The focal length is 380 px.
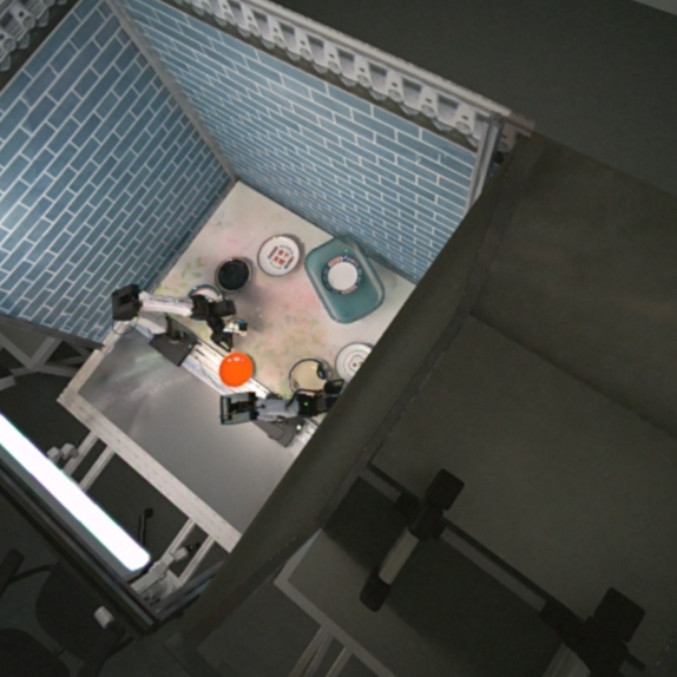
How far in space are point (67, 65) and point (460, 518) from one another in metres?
1.924

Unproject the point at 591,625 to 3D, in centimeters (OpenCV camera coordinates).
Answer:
(77.6, 88.0, 107.8)

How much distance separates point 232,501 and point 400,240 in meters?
1.217

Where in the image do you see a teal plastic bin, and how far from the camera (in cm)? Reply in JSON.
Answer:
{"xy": [347, 309], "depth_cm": 165.5}

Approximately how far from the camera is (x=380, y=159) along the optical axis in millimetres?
1057

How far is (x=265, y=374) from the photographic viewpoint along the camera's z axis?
165.9cm

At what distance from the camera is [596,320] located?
3.441ft

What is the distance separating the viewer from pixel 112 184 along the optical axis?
151.1 centimetres

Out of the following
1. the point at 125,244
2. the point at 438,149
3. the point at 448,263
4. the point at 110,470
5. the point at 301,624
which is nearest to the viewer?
the point at 448,263

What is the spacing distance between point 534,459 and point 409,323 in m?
0.963

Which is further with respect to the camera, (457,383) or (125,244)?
(125,244)

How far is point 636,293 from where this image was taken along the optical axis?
2.803 ft

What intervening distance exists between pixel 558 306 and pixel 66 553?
1277 millimetres

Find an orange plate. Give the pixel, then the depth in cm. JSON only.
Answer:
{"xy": [236, 376], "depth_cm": 167.5}

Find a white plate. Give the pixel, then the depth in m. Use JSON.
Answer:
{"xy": [347, 268], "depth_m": 1.697}

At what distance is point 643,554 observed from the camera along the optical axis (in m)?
1.226

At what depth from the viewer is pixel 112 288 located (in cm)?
174.7

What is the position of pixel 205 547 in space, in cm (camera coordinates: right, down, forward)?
(-52.7, 84.9, 153.2)

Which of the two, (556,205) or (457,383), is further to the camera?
(457,383)

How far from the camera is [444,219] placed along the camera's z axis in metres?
1.115
